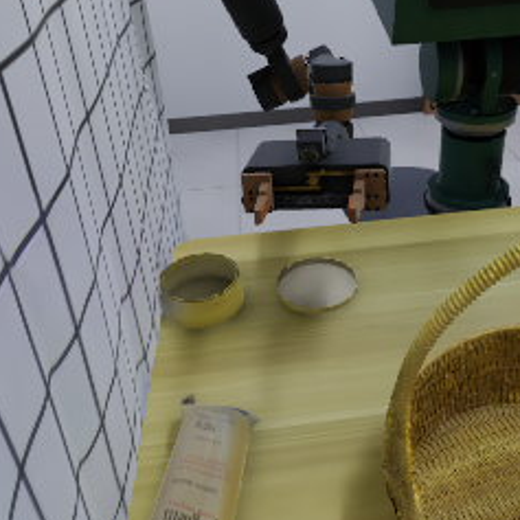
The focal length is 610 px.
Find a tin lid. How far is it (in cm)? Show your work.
Pixel: (321, 295)
Edges: (277, 285), (357, 285)
Span in the image = 357 - 277 = 80 px
Physical span ~ 9.8 cm
Distance = focal length * physical span / span in the image = 610 * 9.8 / 80 = 74.7 cm
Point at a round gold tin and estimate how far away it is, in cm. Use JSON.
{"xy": [196, 284], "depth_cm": 75.6}
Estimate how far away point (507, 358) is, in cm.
55.2
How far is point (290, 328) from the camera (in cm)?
68.2
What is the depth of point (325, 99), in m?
0.73
